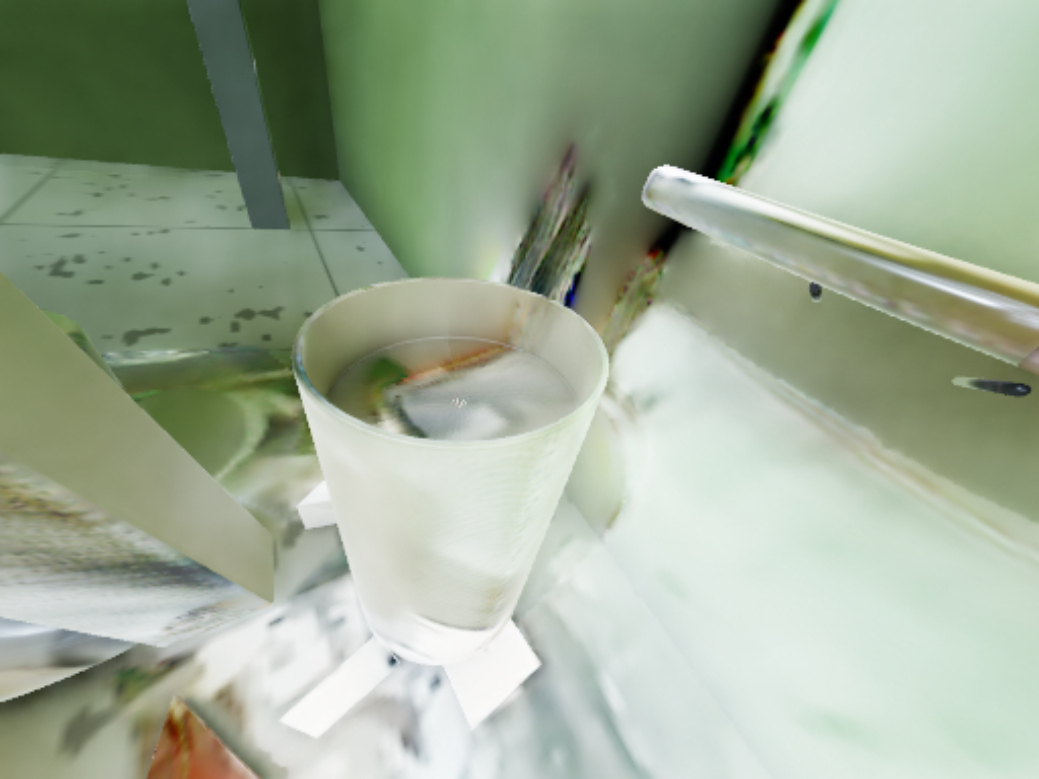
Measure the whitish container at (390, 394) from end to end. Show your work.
Real span ≈ 13.0 cm
Endpoints: (426, 278), (518, 598)
Span in pixels = sqrt((518 - 426)^2 + (598 - 278)^2) = 333 px
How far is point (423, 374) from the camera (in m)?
0.12
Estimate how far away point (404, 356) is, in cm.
12.9
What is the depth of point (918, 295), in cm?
6.2
